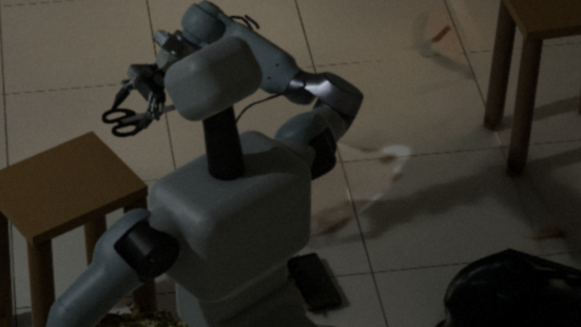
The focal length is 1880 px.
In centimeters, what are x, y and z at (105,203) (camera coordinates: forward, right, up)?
(411.2, -40.4, -8.6)

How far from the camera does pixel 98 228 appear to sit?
4435mm

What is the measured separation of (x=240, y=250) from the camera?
3.63 meters

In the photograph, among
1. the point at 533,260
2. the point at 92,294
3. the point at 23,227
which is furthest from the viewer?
the point at 533,260

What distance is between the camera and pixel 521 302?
424.4 cm

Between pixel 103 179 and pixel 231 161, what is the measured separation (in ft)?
2.08

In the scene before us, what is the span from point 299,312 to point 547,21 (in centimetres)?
122.6

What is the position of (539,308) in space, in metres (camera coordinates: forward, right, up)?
(4.236, 0.559, -0.326)

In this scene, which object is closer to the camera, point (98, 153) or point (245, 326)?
point (245, 326)

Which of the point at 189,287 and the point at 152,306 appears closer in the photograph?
the point at 189,287

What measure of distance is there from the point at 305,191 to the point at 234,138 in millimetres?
191

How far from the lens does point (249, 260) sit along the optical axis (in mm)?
3668

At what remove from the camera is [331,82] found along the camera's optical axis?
161.42 inches

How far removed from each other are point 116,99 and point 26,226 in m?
0.41

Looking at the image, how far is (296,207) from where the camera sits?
12.123ft

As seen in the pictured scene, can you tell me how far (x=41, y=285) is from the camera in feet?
13.49

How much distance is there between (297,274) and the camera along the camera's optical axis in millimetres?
4564
